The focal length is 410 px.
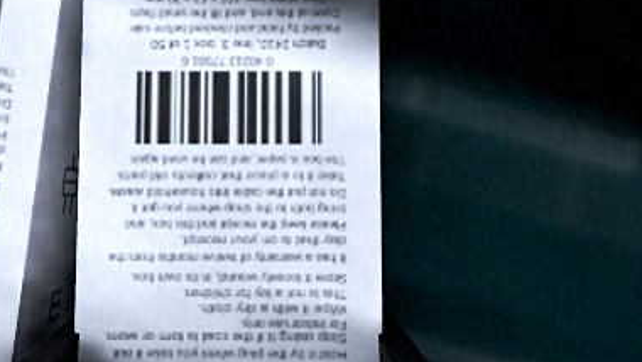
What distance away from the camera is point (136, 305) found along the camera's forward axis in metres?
0.078

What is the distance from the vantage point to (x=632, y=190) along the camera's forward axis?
12.2 centimetres

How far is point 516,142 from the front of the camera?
0.392ft

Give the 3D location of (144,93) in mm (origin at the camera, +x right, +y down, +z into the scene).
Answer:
(-37, -18, 81)

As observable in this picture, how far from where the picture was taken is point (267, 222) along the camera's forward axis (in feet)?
0.268

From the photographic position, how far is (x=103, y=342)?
7.7cm

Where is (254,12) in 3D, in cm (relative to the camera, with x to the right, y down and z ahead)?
(-1.4, -3.5, 8.4)

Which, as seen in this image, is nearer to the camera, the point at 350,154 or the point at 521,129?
the point at 350,154

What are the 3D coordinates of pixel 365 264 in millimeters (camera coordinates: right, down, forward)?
(8, 17, 83)

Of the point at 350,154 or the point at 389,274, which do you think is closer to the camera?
the point at 350,154

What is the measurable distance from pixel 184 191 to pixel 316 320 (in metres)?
0.037

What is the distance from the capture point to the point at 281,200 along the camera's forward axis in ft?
0.270

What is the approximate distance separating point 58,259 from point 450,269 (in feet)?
0.328

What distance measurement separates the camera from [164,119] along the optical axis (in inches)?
3.18

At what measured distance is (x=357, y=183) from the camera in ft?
0.275

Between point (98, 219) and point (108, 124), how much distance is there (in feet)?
0.064

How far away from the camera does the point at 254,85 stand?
8.3cm

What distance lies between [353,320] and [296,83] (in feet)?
0.162

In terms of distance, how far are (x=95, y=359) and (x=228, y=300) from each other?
29 millimetres

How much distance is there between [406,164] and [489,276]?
0.038 meters
